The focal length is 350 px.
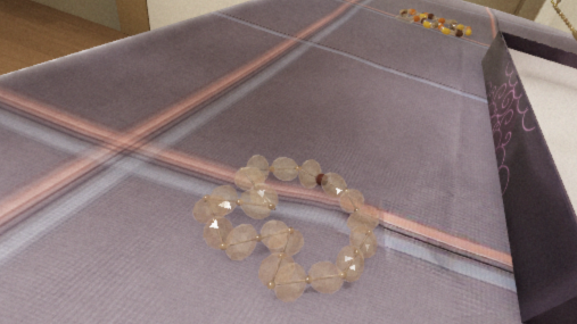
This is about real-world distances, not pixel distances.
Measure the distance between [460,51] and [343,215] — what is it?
0.985 feet

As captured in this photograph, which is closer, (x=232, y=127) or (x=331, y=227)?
(x=331, y=227)

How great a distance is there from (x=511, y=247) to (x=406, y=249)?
0.154 ft

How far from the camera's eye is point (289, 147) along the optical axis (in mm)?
167

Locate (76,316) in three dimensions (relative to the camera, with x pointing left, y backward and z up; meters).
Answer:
(0.053, -0.093, -0.040)

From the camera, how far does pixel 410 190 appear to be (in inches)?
6.00

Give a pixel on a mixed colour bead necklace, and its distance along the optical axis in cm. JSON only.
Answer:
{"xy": [419, 17], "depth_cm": 41.7}

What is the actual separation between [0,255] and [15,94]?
0.307ft

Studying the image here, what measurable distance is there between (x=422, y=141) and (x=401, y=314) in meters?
0.115

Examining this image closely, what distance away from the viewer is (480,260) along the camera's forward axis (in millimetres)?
122

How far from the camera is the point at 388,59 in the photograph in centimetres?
29.3

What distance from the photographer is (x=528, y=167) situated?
0.476ft

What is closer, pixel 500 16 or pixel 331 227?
pixel 331 227

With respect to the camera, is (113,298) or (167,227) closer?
(113,298)

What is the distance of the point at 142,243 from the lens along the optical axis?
11.3 centimetres

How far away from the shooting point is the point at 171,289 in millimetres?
101

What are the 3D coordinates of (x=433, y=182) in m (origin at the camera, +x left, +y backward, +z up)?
(-0.070, -0.160, -0.010)

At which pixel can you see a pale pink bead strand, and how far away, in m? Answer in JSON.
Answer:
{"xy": [362, 229], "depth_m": 0.114}

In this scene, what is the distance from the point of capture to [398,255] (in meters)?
0.120
